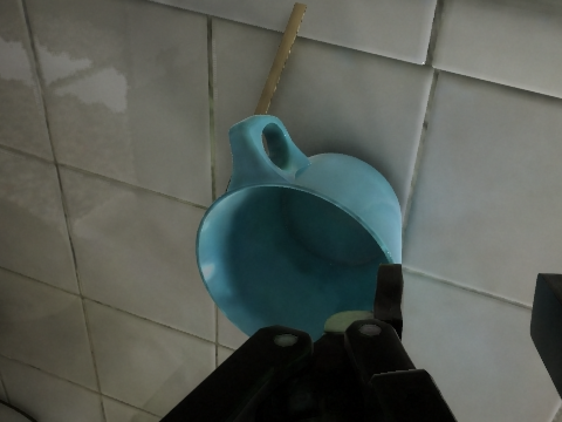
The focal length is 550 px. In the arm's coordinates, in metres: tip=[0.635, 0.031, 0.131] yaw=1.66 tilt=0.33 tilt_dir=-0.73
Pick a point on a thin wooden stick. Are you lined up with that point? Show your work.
Thin wooden stick: pixel (292, 32)
Spot straight below the gripper: (497, 160)
Offset right in the image ≈ -0.100 m
Offset up in the image ≈ 0.049 m
Image right, in the arm's axes = (cos(yaw), sin(yaw)) = (cos(1.66), sin(1.66)) = (-0.089, 0.996)
Image up, in the arm's axes = (-sin(yaw), cos(yaw)) = (-0.996, -0.089)
Move = offset right × image right + offset up × image up = -0.100 × (-0.089, 0.996) + 0.049 × (-0.996, -0.089) = (-0.040, -0.104) m
Target = tip + move = (0.635, 0.031) + (-0.040, -0.104) = (0.595, -0.073) m
Length of the move = √((-0.040)² + (-0.104)²) = 0.111 m
Lined up (within 0.02 m)? 0.111 ≥ 0.02, so no
